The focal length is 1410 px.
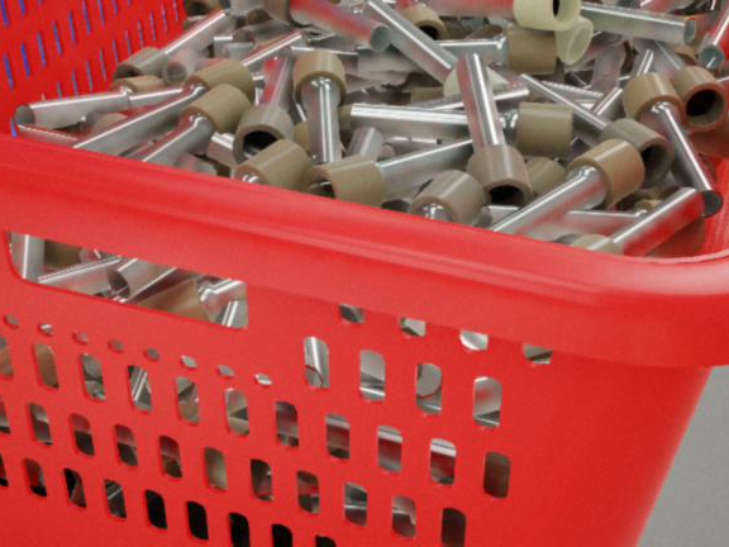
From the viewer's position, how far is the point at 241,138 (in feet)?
1.719

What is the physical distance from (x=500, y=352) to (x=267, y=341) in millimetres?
64

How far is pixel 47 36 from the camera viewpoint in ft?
2.013

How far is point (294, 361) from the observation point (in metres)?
0.375

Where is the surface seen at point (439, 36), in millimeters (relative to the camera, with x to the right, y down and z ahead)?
(34, -106, 630)

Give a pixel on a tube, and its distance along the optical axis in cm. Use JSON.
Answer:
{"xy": [314, 95], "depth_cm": 56.1}

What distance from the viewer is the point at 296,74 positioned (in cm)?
57.7

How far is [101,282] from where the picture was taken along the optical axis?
0.500 meters

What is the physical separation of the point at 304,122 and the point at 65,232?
221mm

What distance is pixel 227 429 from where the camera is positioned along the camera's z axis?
1.318 ft

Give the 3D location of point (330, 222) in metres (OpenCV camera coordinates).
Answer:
(-0.008, -0.012, 0.328)

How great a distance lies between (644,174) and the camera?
0.540 m

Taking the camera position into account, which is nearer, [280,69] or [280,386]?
[280,386]

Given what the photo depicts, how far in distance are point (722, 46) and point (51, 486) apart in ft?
1.190

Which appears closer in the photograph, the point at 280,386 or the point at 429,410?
the point at 280,386

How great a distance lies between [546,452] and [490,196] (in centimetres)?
15.8

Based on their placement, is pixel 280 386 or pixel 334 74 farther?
pixel 334 74

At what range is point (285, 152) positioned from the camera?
0.501 meters
